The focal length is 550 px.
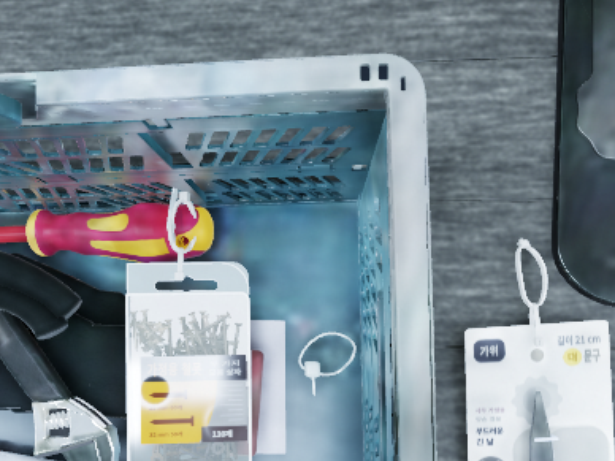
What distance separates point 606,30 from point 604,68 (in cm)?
2.1

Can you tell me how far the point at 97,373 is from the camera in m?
0.277

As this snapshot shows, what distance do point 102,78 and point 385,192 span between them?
91 millimetres

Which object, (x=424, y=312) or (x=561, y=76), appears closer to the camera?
(x=424, y=312)

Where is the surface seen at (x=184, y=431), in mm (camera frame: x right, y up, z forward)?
(-60, -99, 254)

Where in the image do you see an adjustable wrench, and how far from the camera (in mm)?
[67, 411], 265 mm

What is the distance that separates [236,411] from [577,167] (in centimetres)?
22.1

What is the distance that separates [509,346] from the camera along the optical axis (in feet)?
0.939

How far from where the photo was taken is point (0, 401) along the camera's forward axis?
0.277 metres

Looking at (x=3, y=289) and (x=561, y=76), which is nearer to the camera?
(x=3, y=289)

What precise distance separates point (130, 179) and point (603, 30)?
0.262m

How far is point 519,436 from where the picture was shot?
0.912 ft

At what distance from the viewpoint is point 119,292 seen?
0.976 feet

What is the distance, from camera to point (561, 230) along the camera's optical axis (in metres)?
0.300

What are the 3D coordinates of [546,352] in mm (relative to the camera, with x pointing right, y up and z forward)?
(124, -66, 285)

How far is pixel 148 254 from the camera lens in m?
0.281

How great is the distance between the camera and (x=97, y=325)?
0.927 feet

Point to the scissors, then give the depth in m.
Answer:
(519, 445), 0.277 m
